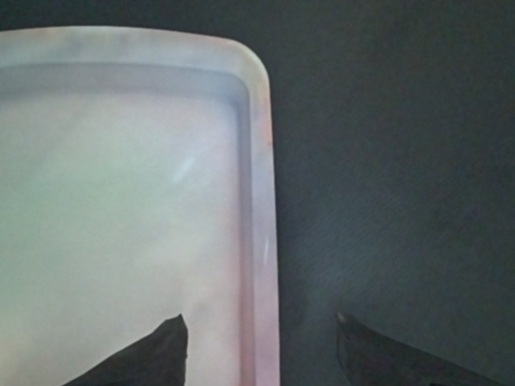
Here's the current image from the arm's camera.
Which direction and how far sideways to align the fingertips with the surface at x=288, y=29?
1.7 cm to the right
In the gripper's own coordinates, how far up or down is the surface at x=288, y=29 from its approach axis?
12.8 cm up
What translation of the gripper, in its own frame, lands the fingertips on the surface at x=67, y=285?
7.9 cm to the left, then 1.2 cm up, then 1.4 cm forward
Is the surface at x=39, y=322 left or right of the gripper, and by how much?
9.0 cm to the left
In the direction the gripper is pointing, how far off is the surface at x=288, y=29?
around 1.5 cm
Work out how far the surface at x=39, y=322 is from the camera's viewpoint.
around 7.5 cm
